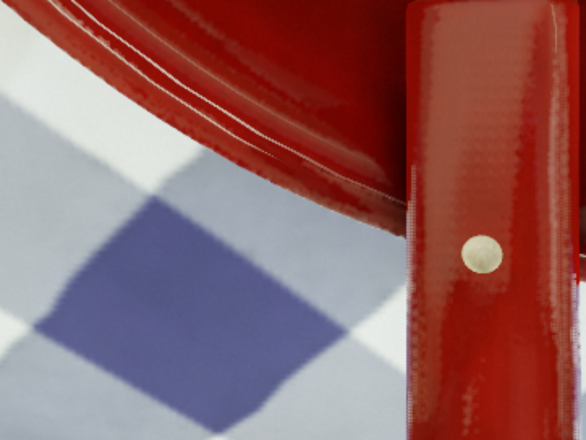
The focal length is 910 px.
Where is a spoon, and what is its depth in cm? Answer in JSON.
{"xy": [496, 398], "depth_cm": 7.7}
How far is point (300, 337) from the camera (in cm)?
17.0
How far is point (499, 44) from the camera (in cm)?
6.9
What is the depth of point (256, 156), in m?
0.077
